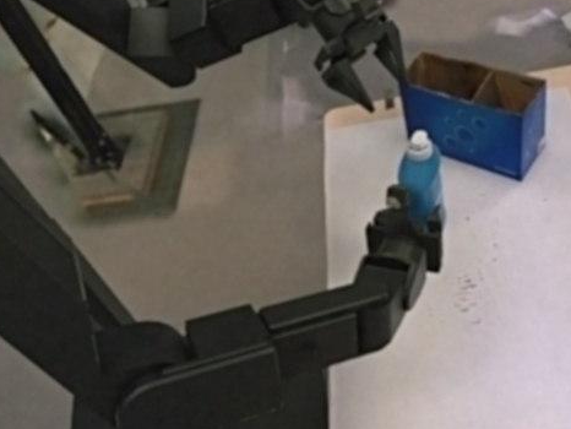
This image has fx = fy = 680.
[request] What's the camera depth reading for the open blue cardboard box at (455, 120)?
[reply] 1206 mm
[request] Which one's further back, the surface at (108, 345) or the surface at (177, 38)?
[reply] The surface at (177, 38)
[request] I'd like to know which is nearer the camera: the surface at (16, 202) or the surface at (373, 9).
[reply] The surface at (16, 202)
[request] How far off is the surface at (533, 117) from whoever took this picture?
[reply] 1143 mm
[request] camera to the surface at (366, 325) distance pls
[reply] 776 mm
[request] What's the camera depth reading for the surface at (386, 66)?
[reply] 934 mm
